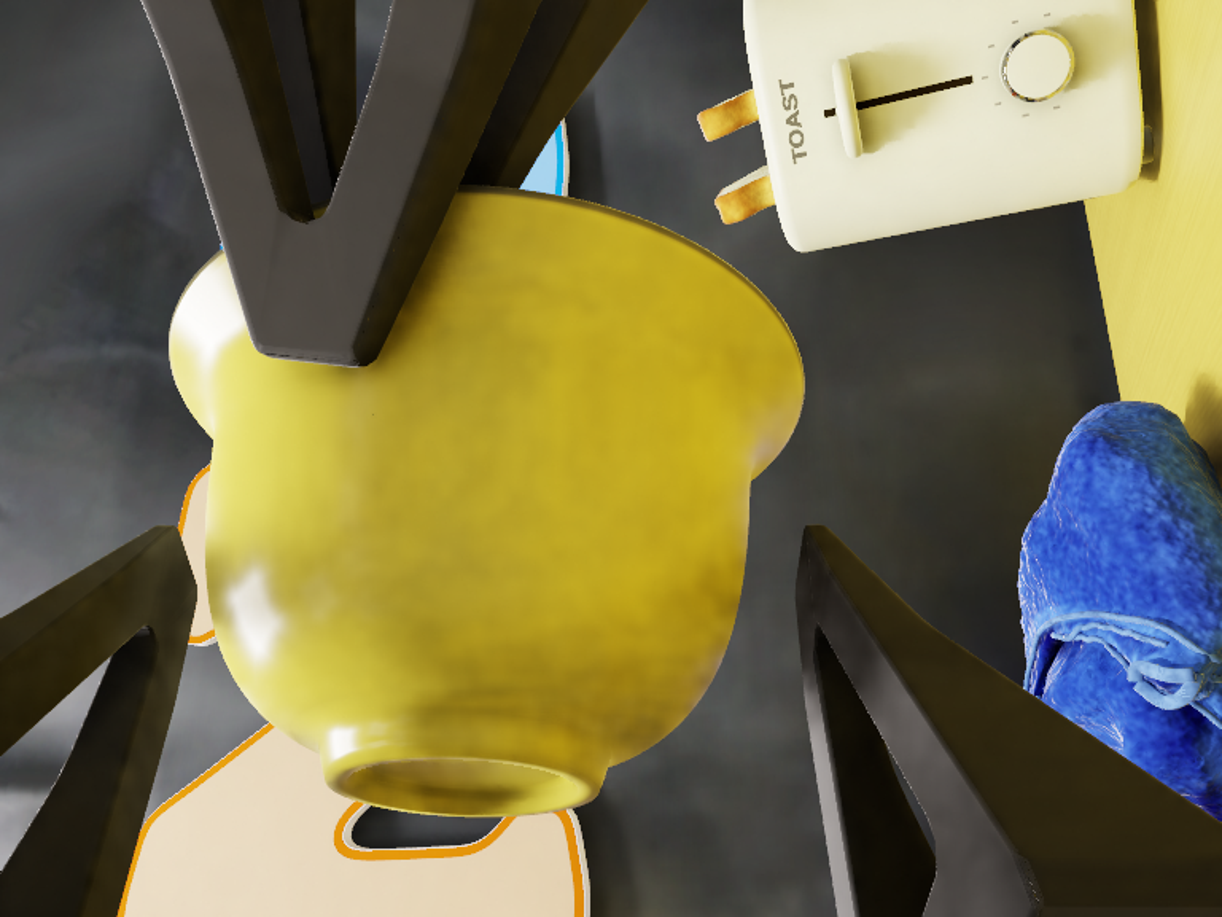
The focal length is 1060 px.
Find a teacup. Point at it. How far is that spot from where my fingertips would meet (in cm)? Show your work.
Where the fingertips would meet: at (494, 556), depth ≈ 15.5 cm
Teacup: at (373, 593), depth ≈ 11.0 cm
Ahead = object depth − fingertip depth = 11.0 − 15.5 = -4.5 cm
Right of the fingertips ≈ -0.8 cm
Down from the fingertips ≈ 0.0 cm
Distance = √(ahead² + right² + down²) = √((-4.5)² + (-0.8)² + 0.0²) = 4.6 cm
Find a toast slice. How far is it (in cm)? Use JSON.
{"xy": [754, 198], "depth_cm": 57.4}
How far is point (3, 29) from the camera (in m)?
1.020
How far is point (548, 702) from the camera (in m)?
0.117
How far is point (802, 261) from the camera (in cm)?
71.0
